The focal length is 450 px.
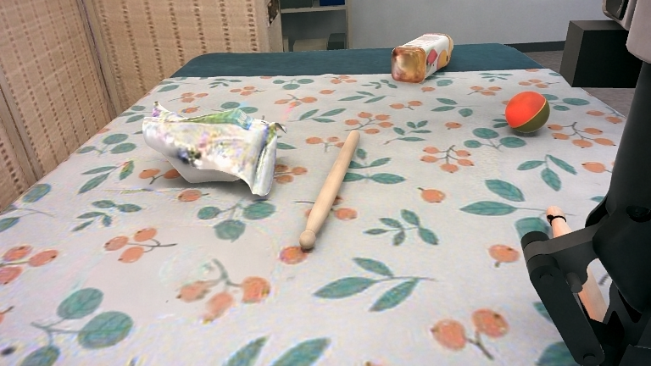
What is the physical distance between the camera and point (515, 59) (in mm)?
883

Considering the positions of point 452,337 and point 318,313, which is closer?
point 452,337

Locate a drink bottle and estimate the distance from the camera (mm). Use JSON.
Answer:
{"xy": [411, 64], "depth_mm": 760}

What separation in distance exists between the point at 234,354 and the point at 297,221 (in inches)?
5.98

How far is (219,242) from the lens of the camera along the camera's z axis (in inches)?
15.41

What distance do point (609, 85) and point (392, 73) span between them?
0.60 m

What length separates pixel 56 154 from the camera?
894 mm

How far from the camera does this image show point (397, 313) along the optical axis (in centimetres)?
30.7

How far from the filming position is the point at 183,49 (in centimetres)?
113.4

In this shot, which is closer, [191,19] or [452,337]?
[452,337]

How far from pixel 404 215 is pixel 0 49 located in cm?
73.2

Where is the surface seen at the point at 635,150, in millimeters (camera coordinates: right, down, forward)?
(107, -11, 155)

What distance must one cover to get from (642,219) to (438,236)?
223 millimetres

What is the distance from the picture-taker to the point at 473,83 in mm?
757

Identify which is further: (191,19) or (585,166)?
(191,19)

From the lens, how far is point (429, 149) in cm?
53.4

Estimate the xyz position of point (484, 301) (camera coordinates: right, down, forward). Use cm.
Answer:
(11.1, 8.2, 31.3)

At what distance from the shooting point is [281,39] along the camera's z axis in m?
1.08
